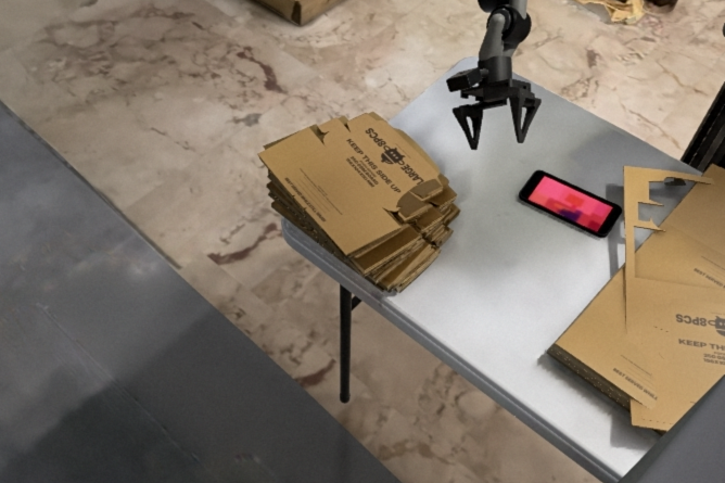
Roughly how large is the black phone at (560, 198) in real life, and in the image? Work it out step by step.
Actual size ≈ 16.8 cm
Edge pixels: (526, 182), (615, 224)
Apparent size = sqrt((615 - 526)^2 + (224 - 182)^2) = 98 px
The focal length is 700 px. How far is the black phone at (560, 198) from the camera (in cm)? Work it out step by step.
Distance = focal length * actual size / apparent size = 700 * 16.8 / 98 = 120.0 cm
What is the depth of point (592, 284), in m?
1.156
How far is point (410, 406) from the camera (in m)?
1.841
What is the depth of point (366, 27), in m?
2.769
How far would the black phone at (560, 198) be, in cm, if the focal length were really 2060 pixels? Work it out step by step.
Distance = focal length * actual size / apparent size = 2060 * 16.8 / 98 = 353.1 cm
